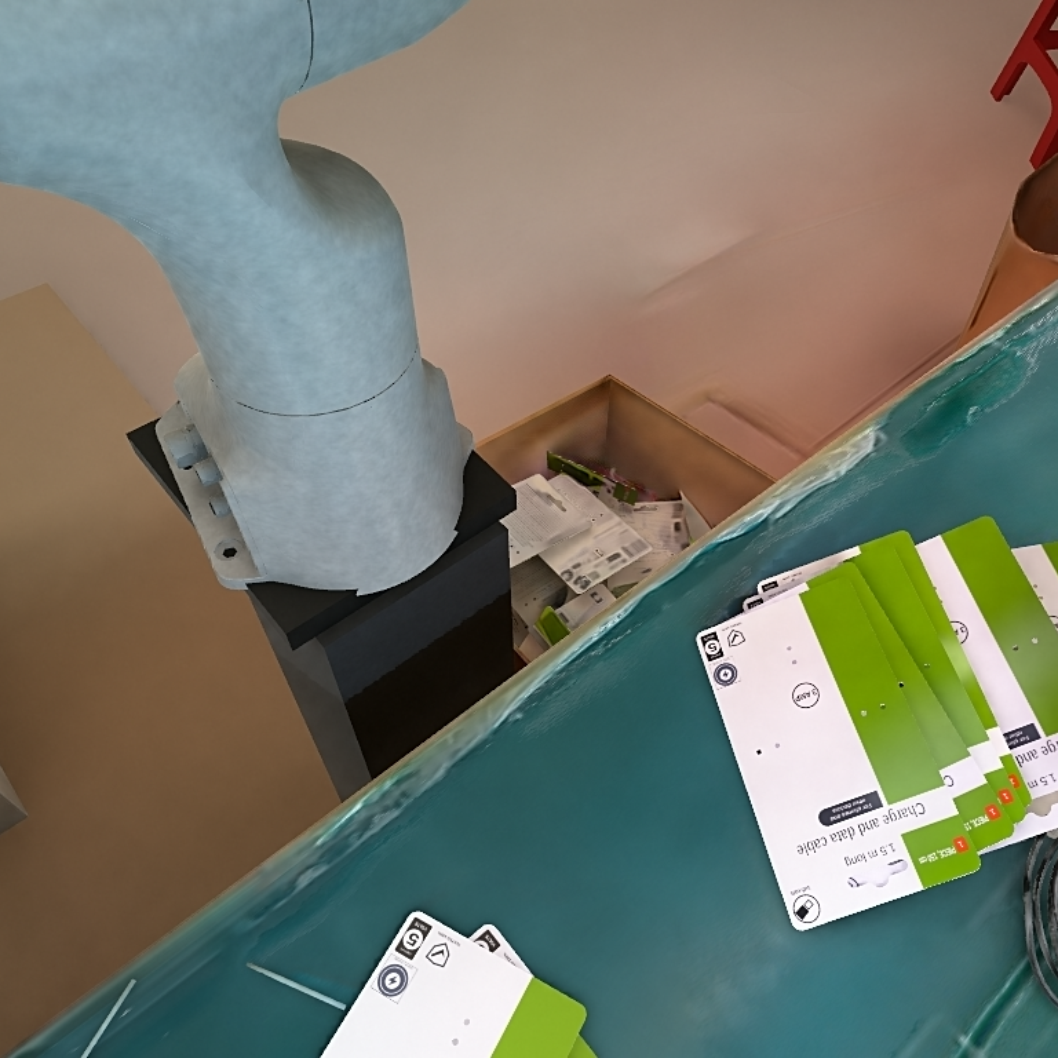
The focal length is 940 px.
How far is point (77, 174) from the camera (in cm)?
31.9
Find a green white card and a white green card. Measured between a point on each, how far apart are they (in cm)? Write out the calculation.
Green white card: at (1000, 612), depth ≈ 53.9 cm
White green card: at (857, 783), depth ≈ 50.8 cm
Gap across the image ≈ 12.7 cm
Depth gap = 53.9 - 50.8 = 3.1 cm
Distance = √(gap across the image² + depth gap²) = √(12.7² + 3.1²) = 13.1 cm
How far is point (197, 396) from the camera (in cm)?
54.5
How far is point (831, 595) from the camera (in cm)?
56.7
